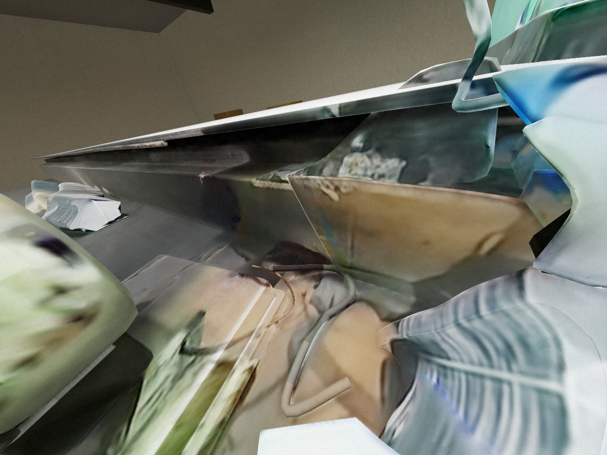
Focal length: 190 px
(1) How far away does the bent cable @ 289,412 sit from the point where this was shot, in cm?
Solution: 15.0 cm
(2) How far into the scene is pixel 512,454, counting from the camera, in cm?
Solution: 7.3 cm
(3) Guess how far pixel 279,291 is from the lens. [cm]
Solution: 23.4 cm
(4) quick q: pixel 50,244 under 4 cm from the cam?
Solution: No
